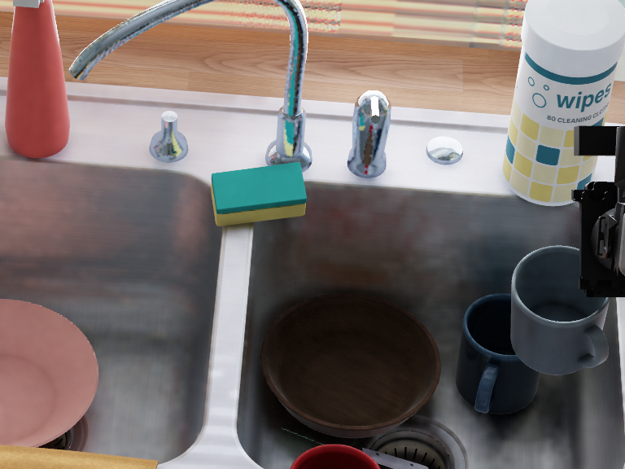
1. Is the distance from the camera to the wooden bowl located at (364, 338) greater than the distance to the grey mug located at (565, 339)? Return a boolean.
true
2. camera to the sponge located at (261, 190) distance pls
In feet, please. Tell me briefly.
Roughly 7.6 feet.
3. What depth would a depth sensor at the camera report for the red spray bottle located at (26, 120) in feet? Tell me briefly.
I'd say 7.6 feet.
